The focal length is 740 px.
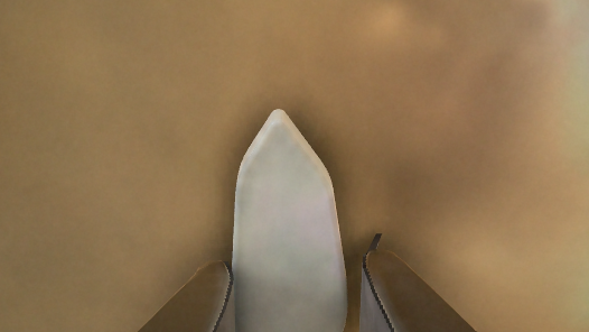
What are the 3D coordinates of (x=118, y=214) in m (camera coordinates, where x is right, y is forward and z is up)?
(-0.024, 0.099, -0.007)

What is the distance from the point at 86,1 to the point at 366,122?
36 mm

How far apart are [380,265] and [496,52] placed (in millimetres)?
29

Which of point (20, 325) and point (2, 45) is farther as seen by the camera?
point (20, 325)

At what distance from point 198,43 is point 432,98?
2.9cm

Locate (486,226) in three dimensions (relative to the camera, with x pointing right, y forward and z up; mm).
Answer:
(26, 100, -8)

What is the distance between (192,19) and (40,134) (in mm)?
25

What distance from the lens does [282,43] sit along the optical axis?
0.09m

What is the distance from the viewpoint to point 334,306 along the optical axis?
0.324 ft

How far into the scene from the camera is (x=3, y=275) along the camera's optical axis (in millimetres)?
104

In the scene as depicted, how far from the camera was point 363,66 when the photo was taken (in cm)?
8.8

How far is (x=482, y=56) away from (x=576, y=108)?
1.4 cm

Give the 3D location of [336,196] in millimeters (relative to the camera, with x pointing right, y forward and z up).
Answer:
(6, 97, -4)

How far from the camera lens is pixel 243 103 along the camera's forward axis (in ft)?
0.30

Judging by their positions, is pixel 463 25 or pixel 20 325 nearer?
pixel 463 25

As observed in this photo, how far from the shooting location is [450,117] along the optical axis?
91 mm

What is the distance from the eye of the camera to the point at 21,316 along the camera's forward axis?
108 millimetres

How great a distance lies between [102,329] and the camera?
4.29 inches

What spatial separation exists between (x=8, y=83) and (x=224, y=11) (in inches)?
1.09

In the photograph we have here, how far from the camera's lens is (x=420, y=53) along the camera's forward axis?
0.09m
